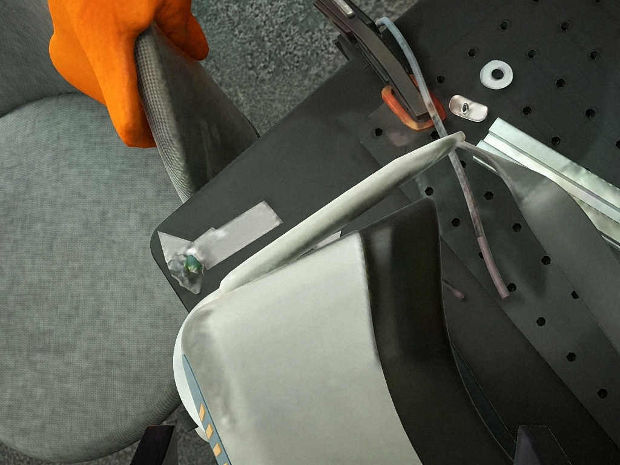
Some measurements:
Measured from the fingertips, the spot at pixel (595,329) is 0.257 m away.
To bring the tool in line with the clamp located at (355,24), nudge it right.
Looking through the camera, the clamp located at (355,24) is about 0.424 m away.
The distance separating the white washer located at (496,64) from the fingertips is 0.303 m.
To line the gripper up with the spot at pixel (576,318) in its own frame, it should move 0.144 m right and 0.062 m down.
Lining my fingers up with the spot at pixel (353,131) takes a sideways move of 0.020 m right.
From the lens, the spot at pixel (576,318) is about 0.396 m away.
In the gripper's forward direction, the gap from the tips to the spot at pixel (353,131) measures 0.295 m.
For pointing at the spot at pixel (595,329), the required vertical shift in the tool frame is down.
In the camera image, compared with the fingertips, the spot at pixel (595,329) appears higher.
